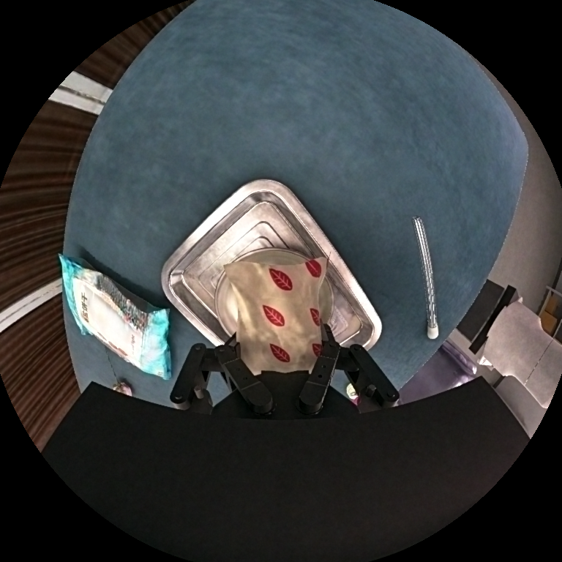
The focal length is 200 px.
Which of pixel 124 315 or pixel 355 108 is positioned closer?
pixel 355 108

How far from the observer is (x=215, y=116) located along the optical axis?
16.2 centimetres

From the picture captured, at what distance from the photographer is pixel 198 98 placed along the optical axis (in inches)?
5.96

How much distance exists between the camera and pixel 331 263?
0.666 feet

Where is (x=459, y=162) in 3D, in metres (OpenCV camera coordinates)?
(0.248, -0.165, 0.170)

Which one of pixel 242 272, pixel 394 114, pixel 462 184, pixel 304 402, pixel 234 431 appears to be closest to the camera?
pixel 234 431

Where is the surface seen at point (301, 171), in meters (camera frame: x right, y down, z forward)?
(0.021, -0.112, 0.188)

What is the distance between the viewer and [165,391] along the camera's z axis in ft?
1.010

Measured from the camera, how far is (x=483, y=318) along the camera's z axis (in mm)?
276

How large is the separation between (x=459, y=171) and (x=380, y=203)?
0.505 ft

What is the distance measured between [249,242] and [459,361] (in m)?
0.620

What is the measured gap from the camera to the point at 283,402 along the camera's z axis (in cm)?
9.9

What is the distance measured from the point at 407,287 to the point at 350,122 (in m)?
0.214

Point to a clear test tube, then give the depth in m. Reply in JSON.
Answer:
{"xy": [429, 275], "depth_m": 0.213}

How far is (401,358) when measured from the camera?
281 mm

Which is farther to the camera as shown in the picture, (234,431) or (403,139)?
(403,139)

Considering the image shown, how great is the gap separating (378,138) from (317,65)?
0.116 meters

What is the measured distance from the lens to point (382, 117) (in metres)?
0.160
